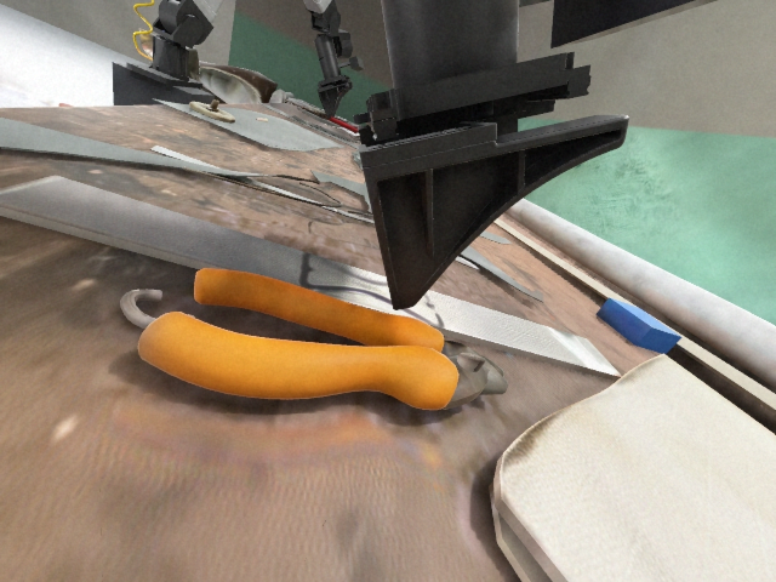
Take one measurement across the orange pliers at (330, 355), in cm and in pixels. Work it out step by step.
Physical span ≈ 13.0 cm
Edges: (163, 314), (486, 395)
Apparent span = √((486 - 163)² + (395 - 314)²) = 333 px
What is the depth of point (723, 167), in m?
0.633
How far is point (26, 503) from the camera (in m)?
0.067
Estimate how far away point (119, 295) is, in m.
0.125
